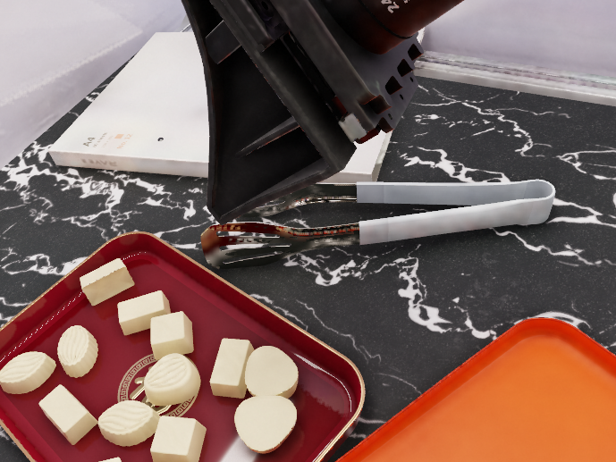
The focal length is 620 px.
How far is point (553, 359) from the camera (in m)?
0.359
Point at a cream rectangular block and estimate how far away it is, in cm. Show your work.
Location: (73, 413)
Edges: (48, 394), (85, 433)
Size in pixels = sqrt((85 - 48)^2 + (433 - 394)^2) = 54 px
Physical size: about 3.6 cm
Distance = focal length * physical size / size in pixels = 620 * 3.6 / 54 = 41.3 cm
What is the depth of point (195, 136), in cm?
55.4
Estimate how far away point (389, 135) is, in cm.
52.1
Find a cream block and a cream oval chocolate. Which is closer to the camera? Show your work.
Cream block: at (182, 432), depth: about 36.1 cm
Cream oval chocolate: at (19, 377), depth: about 41.8 cm
Depths: 36.1 < 41.8
Answer: cream block
